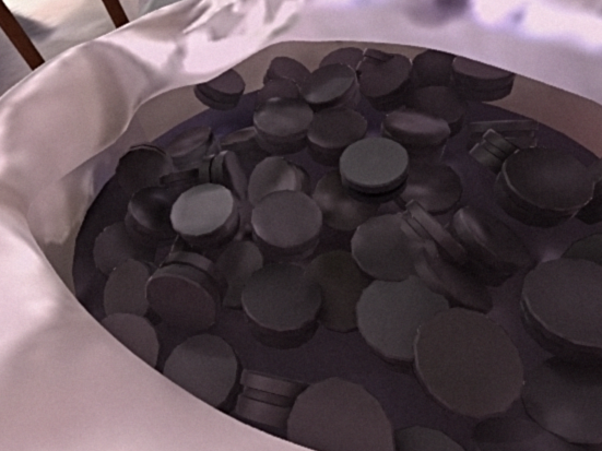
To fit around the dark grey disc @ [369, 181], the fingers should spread 3.3 cm.
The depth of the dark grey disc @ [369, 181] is 20.2 cm.
